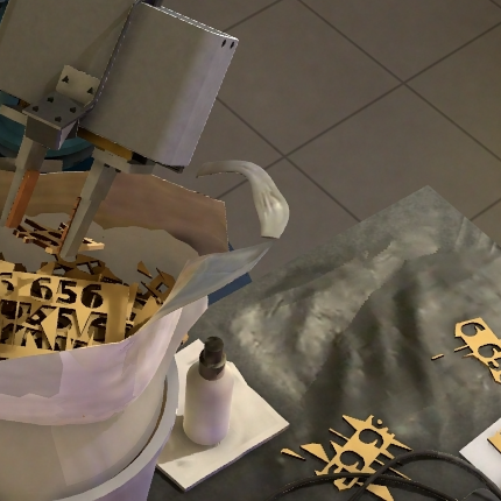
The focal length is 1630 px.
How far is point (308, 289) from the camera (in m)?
1.383
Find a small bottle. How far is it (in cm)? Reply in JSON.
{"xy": [212, 424], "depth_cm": 124.4}
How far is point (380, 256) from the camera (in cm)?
141.0
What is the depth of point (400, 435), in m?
1.294
